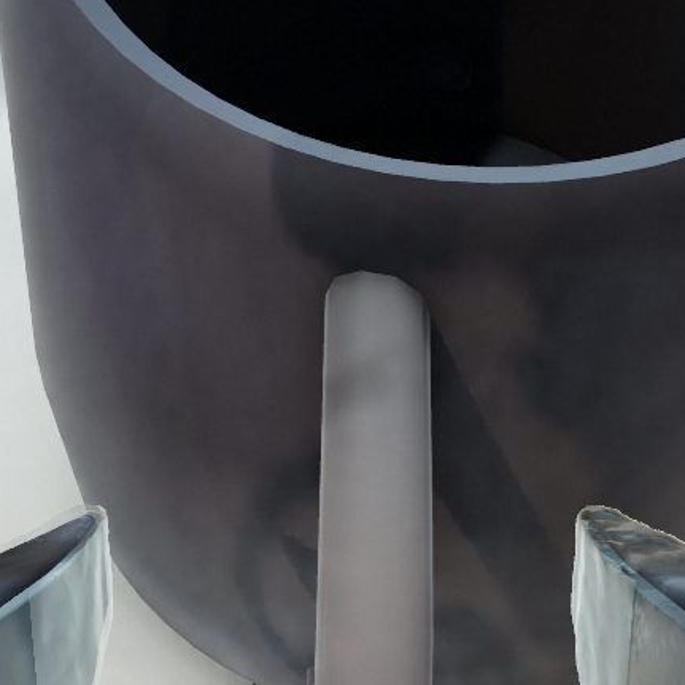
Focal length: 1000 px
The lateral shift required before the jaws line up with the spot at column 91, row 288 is 0.03 meters left.
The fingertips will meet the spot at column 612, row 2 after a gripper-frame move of 0.05 meters right, 0.06 meters up and 0.12 meters forward.
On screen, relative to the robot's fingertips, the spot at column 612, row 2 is higher.
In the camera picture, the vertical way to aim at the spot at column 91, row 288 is up.
